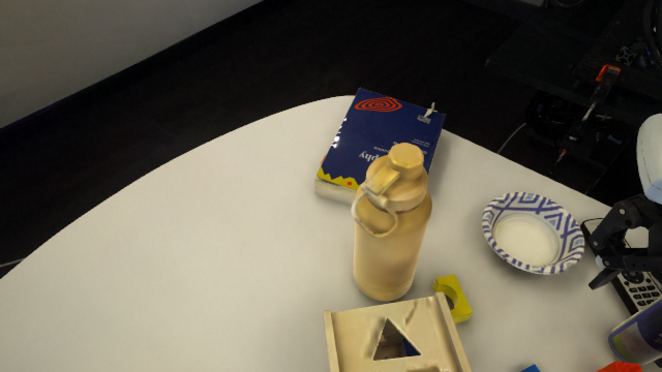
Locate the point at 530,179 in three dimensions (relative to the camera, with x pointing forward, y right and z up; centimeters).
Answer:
(72.5, 36.7, 1.2)

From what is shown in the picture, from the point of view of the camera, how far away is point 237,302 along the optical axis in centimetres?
59.4

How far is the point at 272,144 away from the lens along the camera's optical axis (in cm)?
80.8

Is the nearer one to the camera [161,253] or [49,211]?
[161,253]

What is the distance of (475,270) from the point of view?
613 mm

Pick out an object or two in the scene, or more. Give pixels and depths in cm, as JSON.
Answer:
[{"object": "yellow water bottle", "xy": [382, 277], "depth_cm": 52.7}, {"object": "patterned bowl", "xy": [559, 237], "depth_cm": 63.1}, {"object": "yellow block", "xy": [456, 295], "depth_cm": 56.0}]

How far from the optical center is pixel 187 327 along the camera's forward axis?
572 mm

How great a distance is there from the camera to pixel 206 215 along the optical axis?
27.51 inches

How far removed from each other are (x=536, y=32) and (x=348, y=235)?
543 mm

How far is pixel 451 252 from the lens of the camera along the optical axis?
0.634 m

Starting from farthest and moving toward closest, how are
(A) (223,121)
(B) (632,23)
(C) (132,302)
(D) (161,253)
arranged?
(A) (223,121) > (B) (632,23) > (D) (161,253) > (C) (132,302)

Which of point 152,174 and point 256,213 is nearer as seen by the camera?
point 256,213

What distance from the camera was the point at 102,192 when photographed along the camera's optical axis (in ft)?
5.655

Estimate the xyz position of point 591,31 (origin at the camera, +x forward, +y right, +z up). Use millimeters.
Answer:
(761, 504, 300)

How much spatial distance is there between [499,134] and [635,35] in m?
1.164

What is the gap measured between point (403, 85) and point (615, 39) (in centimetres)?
144.7

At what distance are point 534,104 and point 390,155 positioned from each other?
23.08 inches

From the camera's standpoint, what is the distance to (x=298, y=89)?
2142 mm
